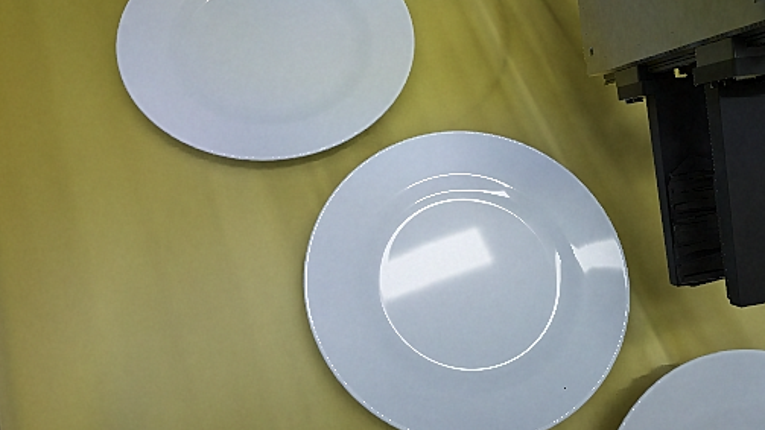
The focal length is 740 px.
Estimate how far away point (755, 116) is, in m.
0.259
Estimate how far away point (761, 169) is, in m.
0.259
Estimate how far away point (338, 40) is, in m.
0.389
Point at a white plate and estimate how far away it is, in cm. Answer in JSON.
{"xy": [466, 245], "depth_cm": 34.2}
